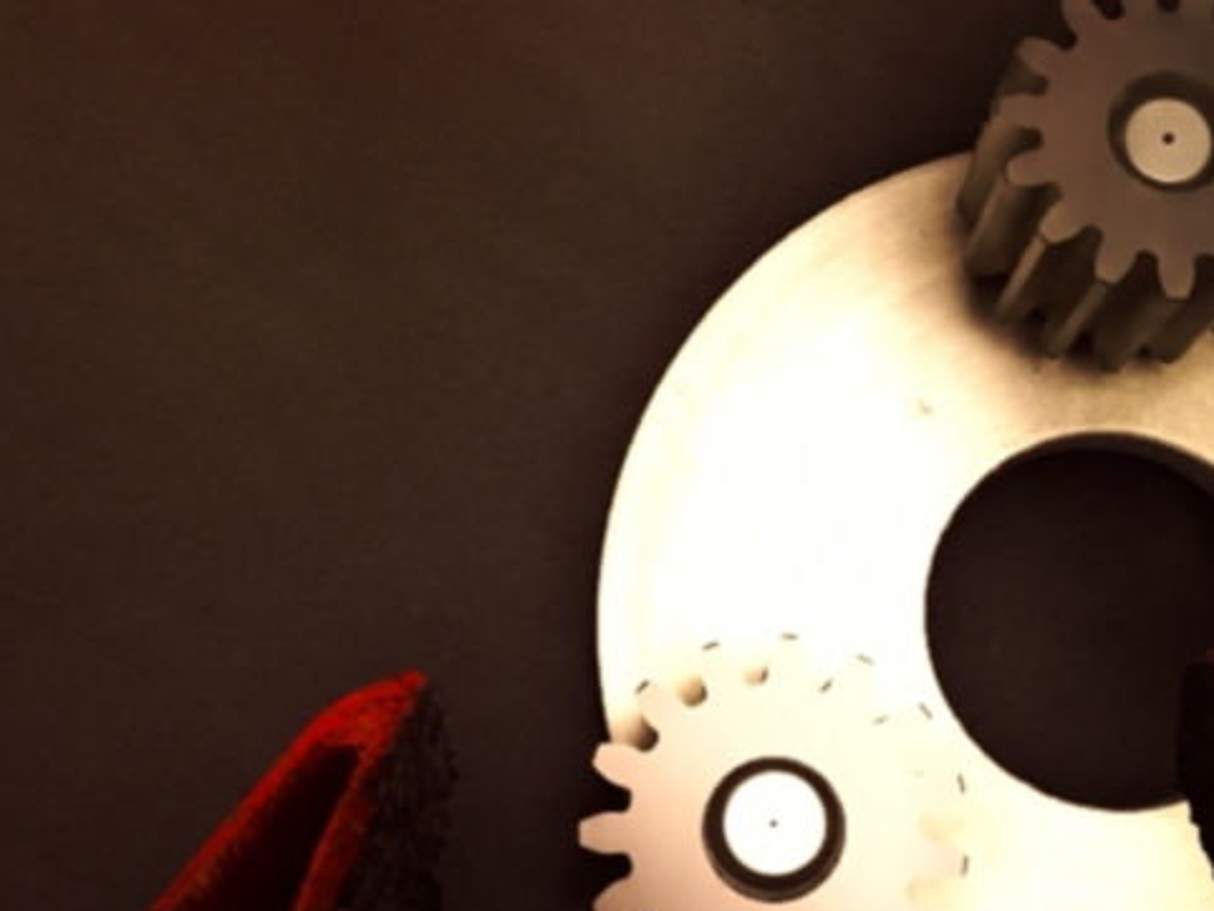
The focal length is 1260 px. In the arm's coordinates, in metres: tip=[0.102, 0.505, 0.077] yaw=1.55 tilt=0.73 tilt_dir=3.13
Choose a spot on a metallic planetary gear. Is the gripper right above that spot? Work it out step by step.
Metallic planetary gear: at (1111, 248)
Going straight down, the gripper lands at: (787, 777)
Error right in the picture ≈ 0.039 m
Error up in the picture ≈ 0.061 m
Picture right, in the arm's axes = (cos(yaw), sin(yaw)) = (cos(1.55), sin(1.55)) = (0.021, 1.000)
Picture up, in the arm's axes = (-sin(yaw), cos(yaw)) = (-1.000, 0.021)
Move = error right × picture right + error up × picture up = 0.039 × (0.021, 1.000) + 0.061 × (-1.000, 0.021) = (-0.060, 0.040) m
Goal = tip + move = (0.102, 0.505) + (-0.060, 0.040) = (0.042, 0.545) m
Distance to move = √((-0.060)² + 0.040²) = 0.072 m
Lined up (within 0.02 m)? 0.072 ≥ 0.02, so no
